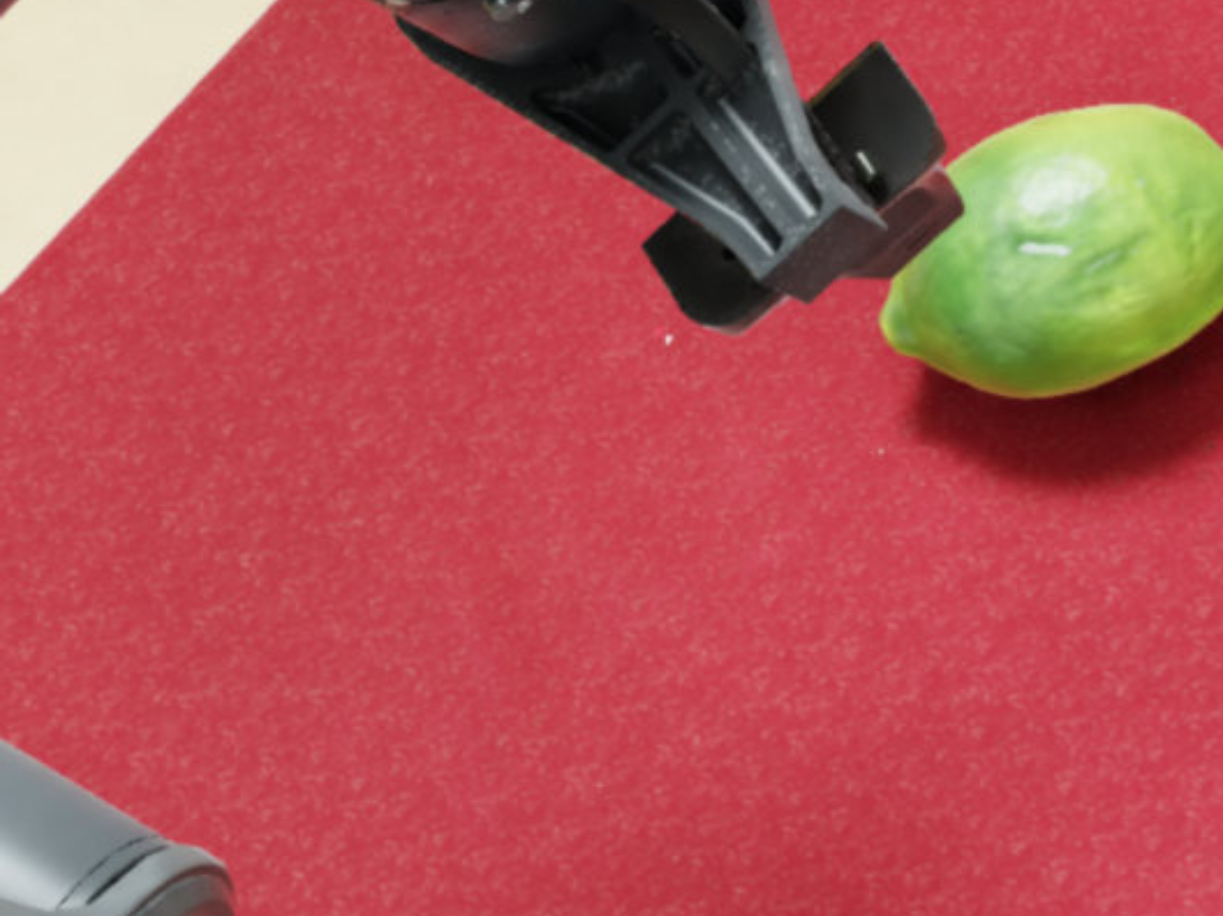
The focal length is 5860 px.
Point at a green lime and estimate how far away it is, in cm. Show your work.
Location: (1069, 232)
Edges: (1011, 397), (1151, 106)
Size in the image = sqrt((1151 - 1011)**2 + (397 - 106)**2) = 323 px
True size ~ 7.1 cm
Depth = focal length * true size / size in the image = 5860 * 7.1 / 323 = 128.8 cm
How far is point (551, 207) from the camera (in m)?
1.36
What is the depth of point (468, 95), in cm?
137.4
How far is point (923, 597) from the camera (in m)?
1.30
